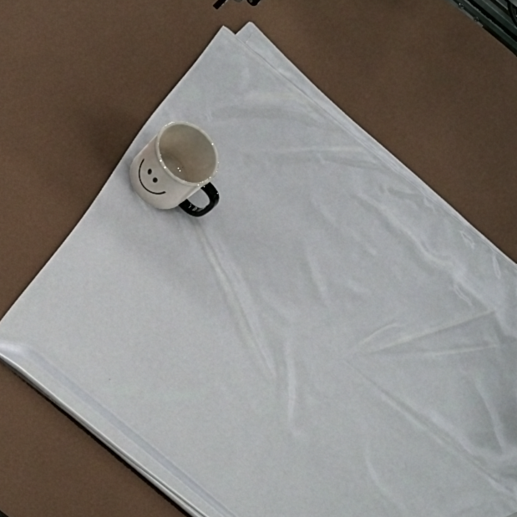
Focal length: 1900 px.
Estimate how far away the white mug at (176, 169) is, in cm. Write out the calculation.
Physical size: about 12.0 cm
Opposite edges: (168, 208), (188, 122)
Apparent size = sqrt((188 - 168)^2 + (208 - 122)^2) = 88 px
Distance = focal length * physical size / apparent size = 1900 * 12.0 / 88 = 259.1 cm
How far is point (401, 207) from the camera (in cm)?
277.2
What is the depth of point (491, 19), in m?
3.906
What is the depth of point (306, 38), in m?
2.833
